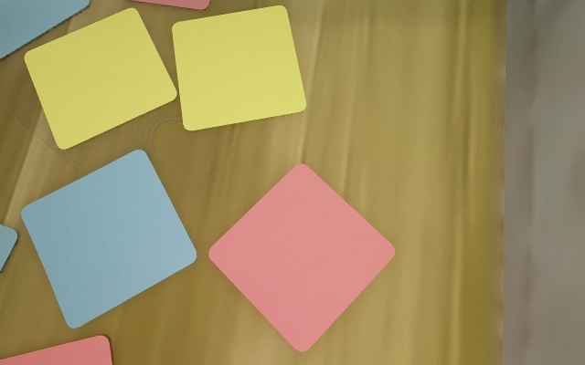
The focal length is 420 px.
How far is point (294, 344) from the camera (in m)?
0.219
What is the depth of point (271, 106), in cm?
25.7
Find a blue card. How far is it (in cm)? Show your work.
Location: (143, 239)
Endpoints: (44, 270), (172, 205)
Apparent span = sqrt((172 - 44)^2 + (270 - 205)^2) = 144 px
Physical span: about 7.8 cm
Distance from the camera = focal length * physical span / apparent span = 420 * 7.8 / 144 = 22.8 cm
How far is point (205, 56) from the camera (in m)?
0.267
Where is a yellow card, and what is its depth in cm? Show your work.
Location: (68, 74)
Endpoints: (41, 103), (157, 50)
Apparent span = sqrt((157 - 41)^2 + (103 - 50)^2) = 128 px
Physical span: about 7.8 cm
Distance from the camera = focal length * physical span / apparent span = 420 * 7.8 / 128 = 25.6 cm
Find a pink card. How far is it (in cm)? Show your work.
Location: (292, 257)
Endpoints: (253, 206), (350, 303)
Apparent span = sqrt((350 - 253)^2 + (303 - 206)^2) = 137 px
Physical span: about 7.5 cm
Distance from the camera = focal length * physical span / apparent span = 420 * 7.5 / 137 = 23.0 cm
